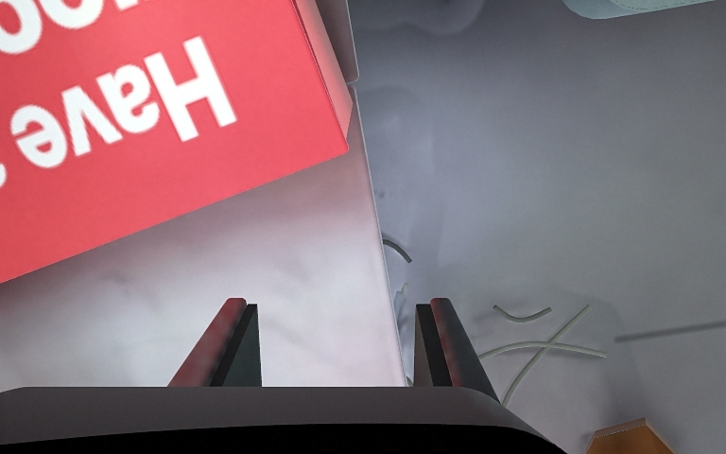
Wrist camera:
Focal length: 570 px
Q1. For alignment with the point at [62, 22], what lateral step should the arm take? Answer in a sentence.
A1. Laterally, the point at [62, 22] lies away from the gripper tips by 0.086 m left.

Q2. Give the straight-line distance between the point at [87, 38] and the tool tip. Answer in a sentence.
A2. The point at [87, 38] is located 0.128 m from the end effector's fingertips.

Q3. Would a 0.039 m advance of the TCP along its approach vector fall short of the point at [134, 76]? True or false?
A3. True.

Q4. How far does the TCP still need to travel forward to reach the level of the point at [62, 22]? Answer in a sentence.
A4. The along-axis distance from the fingertips to the point at [62, 22] works out to 0.074 m.

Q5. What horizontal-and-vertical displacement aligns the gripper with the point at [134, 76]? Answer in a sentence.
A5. Getting the TCP in line with the point at [134, 76] takes 0.066 m left and 0.057 m up.

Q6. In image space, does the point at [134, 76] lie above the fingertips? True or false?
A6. True.

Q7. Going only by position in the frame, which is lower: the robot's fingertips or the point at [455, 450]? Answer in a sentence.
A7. In the frame, the point at [455, 450] appears lower than the robot's fingertips.

